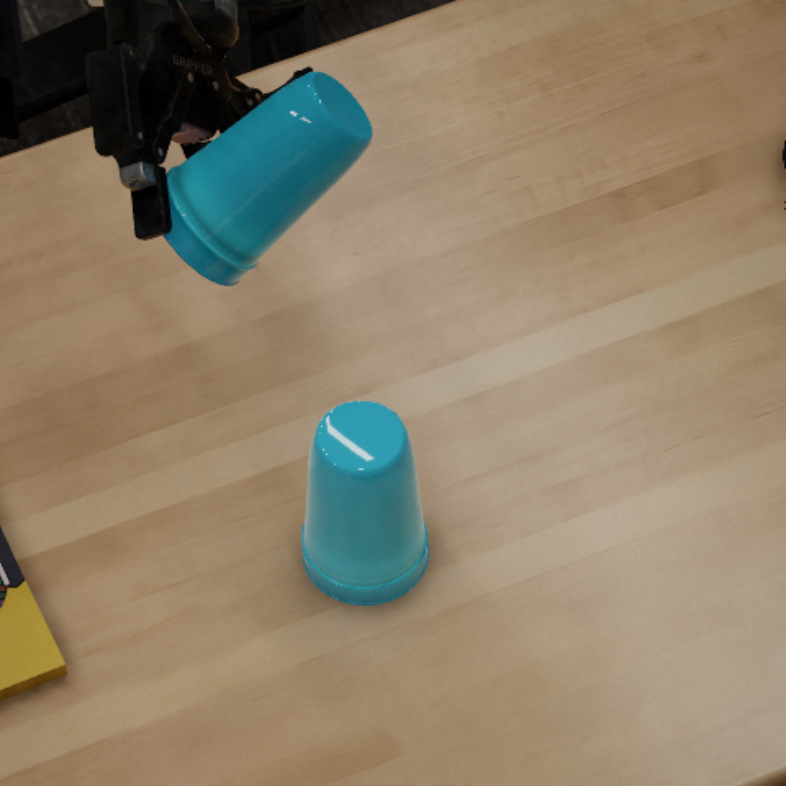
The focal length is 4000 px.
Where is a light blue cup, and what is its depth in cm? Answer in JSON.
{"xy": [230, 210], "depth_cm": 220.1}
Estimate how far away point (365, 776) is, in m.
2.22
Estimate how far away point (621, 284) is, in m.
2.41
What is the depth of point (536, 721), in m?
2.24
